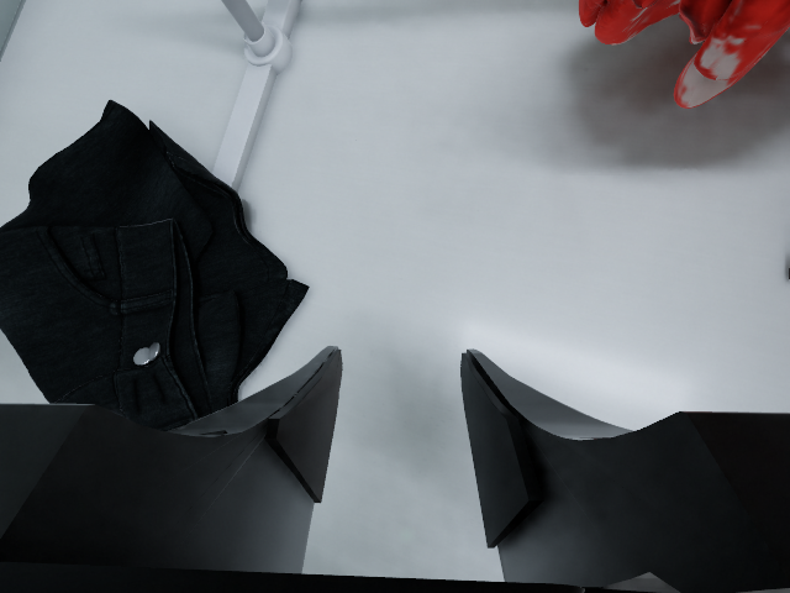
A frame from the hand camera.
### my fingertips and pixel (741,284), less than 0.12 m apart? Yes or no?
No

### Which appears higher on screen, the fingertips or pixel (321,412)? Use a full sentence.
In the picture, the fingertips appear higher than pixel (321,412).

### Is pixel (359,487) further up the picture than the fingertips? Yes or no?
No.

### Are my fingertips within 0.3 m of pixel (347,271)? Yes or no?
Yes

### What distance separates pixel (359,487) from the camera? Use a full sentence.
The camera depth at pixel (359,487) is 0.331 m.

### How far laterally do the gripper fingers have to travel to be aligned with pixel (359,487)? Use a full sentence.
The side offset from the fingertips to pixel (359,487) works out to 0.034 m left.

